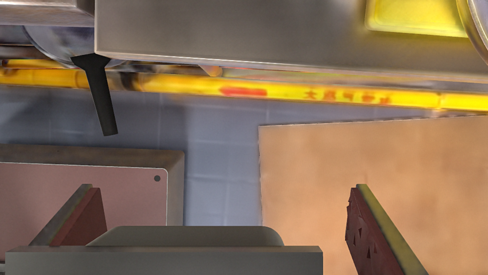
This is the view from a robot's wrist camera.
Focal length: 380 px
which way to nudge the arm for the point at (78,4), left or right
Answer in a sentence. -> Relative to the gripper, the point at (78,4) is on the left.
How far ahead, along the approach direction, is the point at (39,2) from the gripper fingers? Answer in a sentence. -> Moving straight along its axis, the tool tip reaches the level of the point at (39,2) after 156 millimetres.
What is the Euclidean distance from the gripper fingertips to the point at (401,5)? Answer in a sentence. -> The point at (401,5) is located 192 millimetres from the end effector's fingertips.
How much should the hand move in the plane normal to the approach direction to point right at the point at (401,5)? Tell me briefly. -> Move 109 millimetres right and 59 millimetres up.
